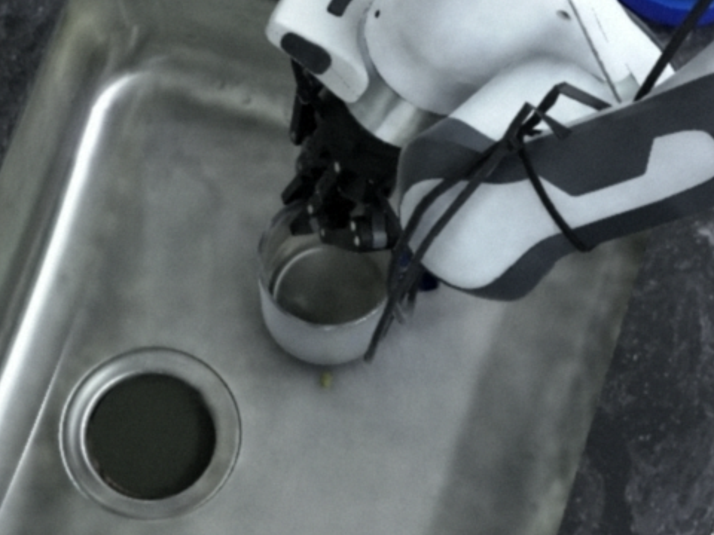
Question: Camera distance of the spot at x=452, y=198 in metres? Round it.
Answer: 1.2

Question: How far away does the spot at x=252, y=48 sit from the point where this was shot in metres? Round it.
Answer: 1.6

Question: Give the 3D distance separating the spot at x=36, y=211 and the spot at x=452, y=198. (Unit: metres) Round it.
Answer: 0.5

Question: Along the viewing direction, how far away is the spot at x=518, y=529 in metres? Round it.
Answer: 1.6

